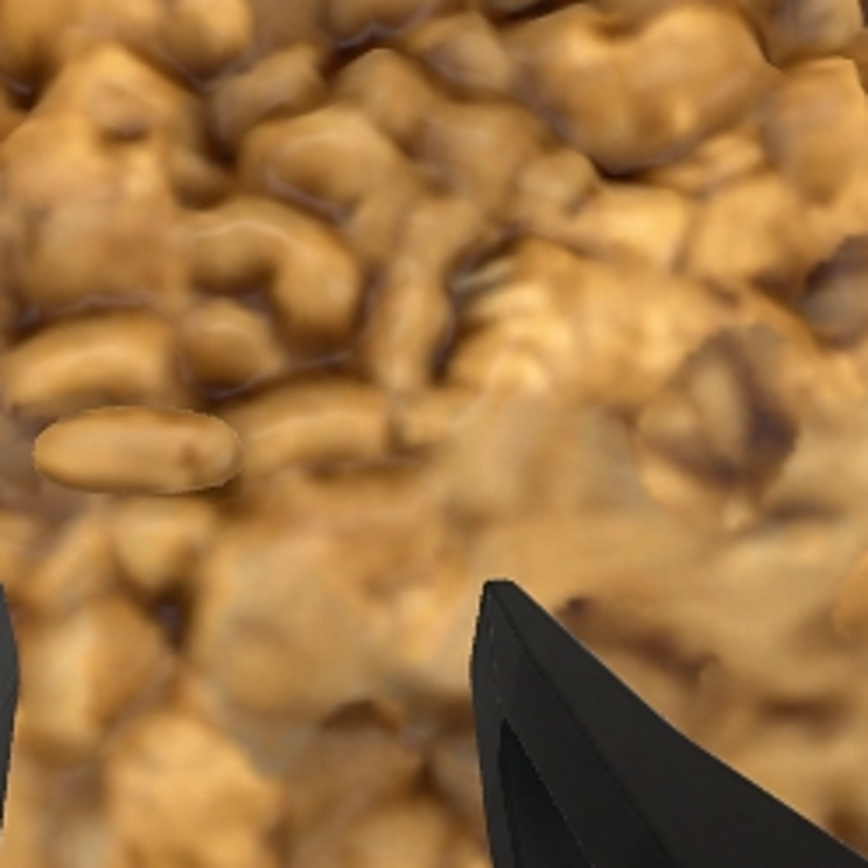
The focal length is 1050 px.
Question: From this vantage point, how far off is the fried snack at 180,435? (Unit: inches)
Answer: Approx. 6.9 inches.

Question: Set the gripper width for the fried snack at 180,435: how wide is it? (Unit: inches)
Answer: Approx. 0.6 inches.

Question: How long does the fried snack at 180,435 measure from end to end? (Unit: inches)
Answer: Approx. 1.4 inches.

